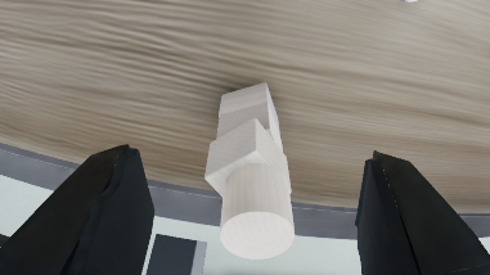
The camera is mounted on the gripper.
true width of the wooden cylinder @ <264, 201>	27 mm
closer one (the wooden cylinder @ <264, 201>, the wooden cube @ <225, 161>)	the wooden cylinder
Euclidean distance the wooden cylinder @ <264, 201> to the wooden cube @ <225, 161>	32 mm
